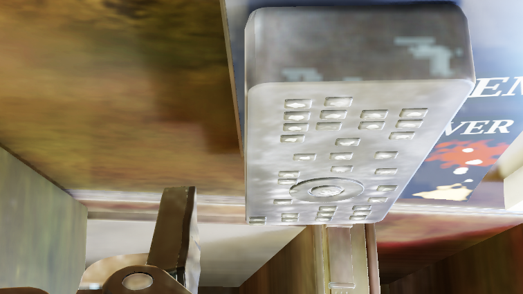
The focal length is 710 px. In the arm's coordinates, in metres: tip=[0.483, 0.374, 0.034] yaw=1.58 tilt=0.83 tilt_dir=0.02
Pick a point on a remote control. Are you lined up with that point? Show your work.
Remote control: pixel (308, 79)
Going straight down, the gripper lands at: (351, 92)
Offset right in the picture ≈ -0.012 m
Offset up in the picture ≈ 0.006 m
Picture right, in the arm's axes = (cos(yaw), sin(yaw)) = (cos(1.58), sin(1.58)) = (-0.009, 1.000)
Picture up, in the arm's axes = (-sin(yaw), cos(yaw)) = (-1.000, -0.009)
Move = offset right · picture right + offset up · picture up = -0.012 · (-0.009, 1.000) + 0.006 · (-1.000, -0.009) = (-0.006, -0.012) m
New position = tip + move = (0.483, 0.374) + (-0.006, -0.012) = (0.477, 0.362) m
Length of the move = √((-0.006)² + (-0.012)²) = 0.013 m
Lined up (within 0.02 m)? 0.013 < 0.02, so yes
